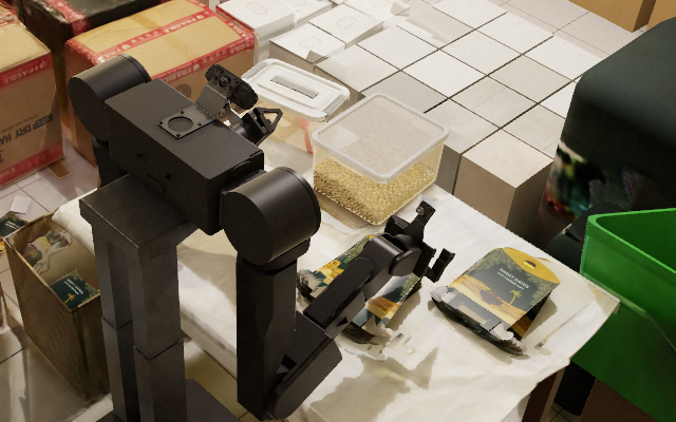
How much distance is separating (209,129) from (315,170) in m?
0.705

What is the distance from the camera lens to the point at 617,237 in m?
2.026

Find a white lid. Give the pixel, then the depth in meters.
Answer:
[268,74], 2.346 meters

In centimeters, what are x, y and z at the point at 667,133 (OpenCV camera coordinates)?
(85.0, -20.1, 246.8)

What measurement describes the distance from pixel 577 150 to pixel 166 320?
58.12 inches

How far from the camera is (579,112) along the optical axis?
2631mm

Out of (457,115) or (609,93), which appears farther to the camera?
(457,115)

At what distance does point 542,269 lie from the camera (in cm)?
202.3

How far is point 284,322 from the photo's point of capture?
1.544m

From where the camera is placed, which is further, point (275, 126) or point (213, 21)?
point (213, 21)

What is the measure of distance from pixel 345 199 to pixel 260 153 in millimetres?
714

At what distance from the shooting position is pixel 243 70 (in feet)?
10.856

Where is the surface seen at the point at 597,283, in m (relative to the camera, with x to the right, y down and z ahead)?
(0.579, 0.162, 2.133)

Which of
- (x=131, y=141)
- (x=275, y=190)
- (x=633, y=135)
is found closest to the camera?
(x=275, y=190)

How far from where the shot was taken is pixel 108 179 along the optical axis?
1712 mm

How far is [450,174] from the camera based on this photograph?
3.105 m

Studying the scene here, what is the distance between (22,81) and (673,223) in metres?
2.065

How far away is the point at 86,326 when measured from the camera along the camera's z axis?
8.075 feet
